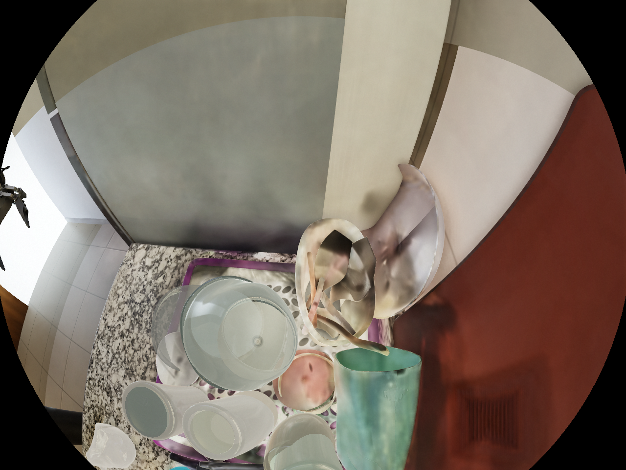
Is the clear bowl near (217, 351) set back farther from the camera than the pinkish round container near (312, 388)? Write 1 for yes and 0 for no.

0

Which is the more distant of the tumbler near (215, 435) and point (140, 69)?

Point (140, 69).

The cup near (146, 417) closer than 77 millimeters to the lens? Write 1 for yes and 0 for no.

0

